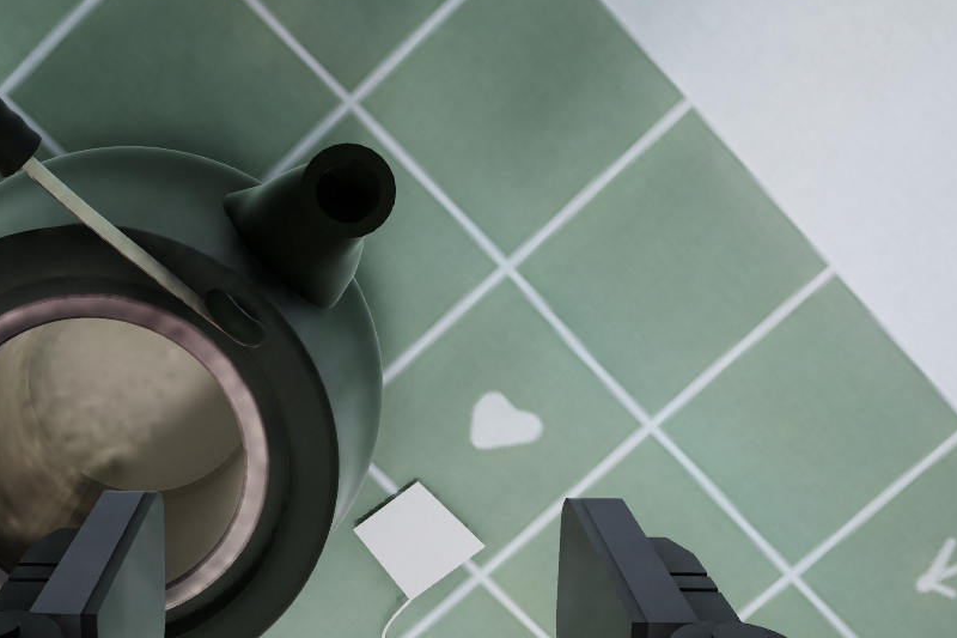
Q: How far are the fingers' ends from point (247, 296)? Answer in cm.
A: Point (247, 296) is 5.5 cm away.
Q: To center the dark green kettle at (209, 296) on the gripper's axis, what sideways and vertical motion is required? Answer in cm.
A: It's 2.3 cm left and 2.7 cm up in the gripper's frame.
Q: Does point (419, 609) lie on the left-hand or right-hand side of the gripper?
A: Hmm, right.
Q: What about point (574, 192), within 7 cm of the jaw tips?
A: No
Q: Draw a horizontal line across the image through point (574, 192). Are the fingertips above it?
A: No.
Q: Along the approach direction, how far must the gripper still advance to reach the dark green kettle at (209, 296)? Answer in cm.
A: 4.2 cm.
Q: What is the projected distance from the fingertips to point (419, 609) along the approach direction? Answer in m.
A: 0.112 m or so.
